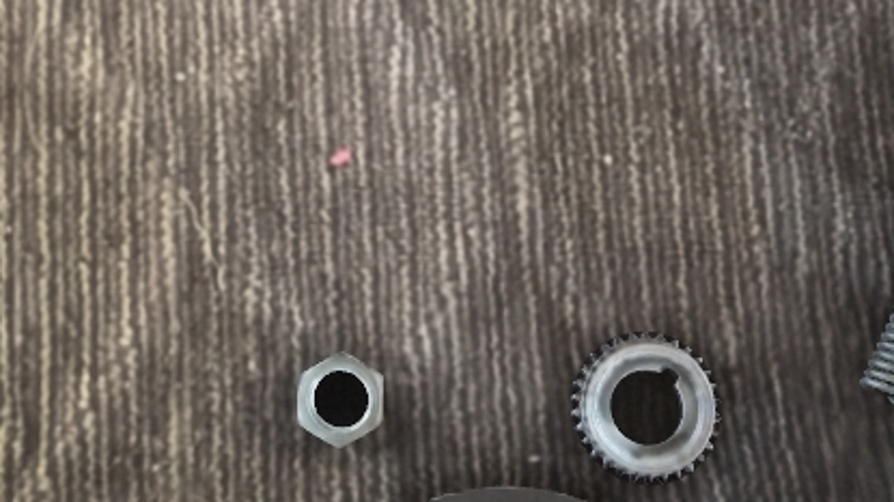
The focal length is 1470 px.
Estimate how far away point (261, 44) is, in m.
0.36
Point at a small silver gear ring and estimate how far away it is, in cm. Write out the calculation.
Position in the image: (619, 388)
Edges: (646, 331), (646, 484)
Apparent size = 484 - 331 = 153 px
Actual size: about 3.4 cm
Distance = focal length * actual size / apparent size = 1470 * 3.4 / 153 = 32.7 cm
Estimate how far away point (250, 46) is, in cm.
35.6
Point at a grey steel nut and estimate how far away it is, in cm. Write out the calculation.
Position in the image: (345, 412)
Edges: (340, 353), (340, 447)
Apparent size = 447 - 353 = 94 px
Actual size: about 2.1 cm
Distance = focal length * actual size / apparent size = 1470 * 2.1 / 94 = 32.8 cm
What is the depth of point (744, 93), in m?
0.36
